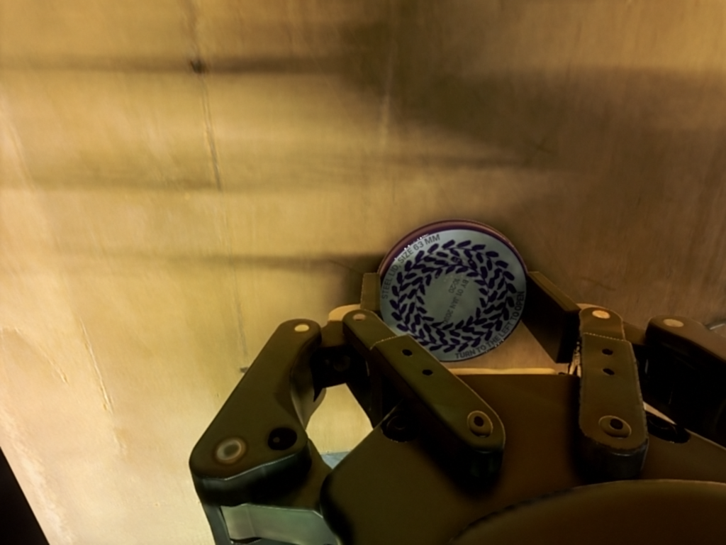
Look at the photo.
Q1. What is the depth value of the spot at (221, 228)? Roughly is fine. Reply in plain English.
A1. About 6 in from the camera.

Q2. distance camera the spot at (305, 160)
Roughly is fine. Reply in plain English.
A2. The depth is 6 in.

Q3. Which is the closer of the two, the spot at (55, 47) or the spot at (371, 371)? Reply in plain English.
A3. The spot at (371, 371) is closer.

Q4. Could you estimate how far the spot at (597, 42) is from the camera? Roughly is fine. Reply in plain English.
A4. Roughly 5 in.

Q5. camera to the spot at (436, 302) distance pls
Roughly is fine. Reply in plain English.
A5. 6 in or so.

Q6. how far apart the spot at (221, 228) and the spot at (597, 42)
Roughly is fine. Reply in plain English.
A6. They're about 6 in apart.

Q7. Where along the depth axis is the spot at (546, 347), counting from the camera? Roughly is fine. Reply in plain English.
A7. About 6 in from the camera.

